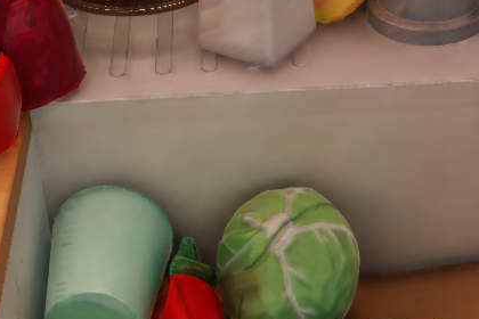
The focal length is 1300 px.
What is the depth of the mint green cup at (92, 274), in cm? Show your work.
Actual size ≈ 4.4 cm
Opposite edges: (50, 261), (157, 294)
Size in pixels = √((157 - 50)² + (294 - 261)²) = 112 px
Distance = focal length · actual size / size in pixels = 1300 · 4.4 / 112 = 51.1 cm
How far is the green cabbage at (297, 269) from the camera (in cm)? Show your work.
Actual size ≈ 5.6 cm
Opposite edges: (216, 269), (359, 269)
Size in pixels = 359 - 216 = 143 px
Distance = focal length · actual size / size in pixels = 1300 · 5.6 / 143 = 50.9 cm
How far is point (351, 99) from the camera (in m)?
0.501
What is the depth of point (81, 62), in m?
0.509
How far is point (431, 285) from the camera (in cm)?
54.6
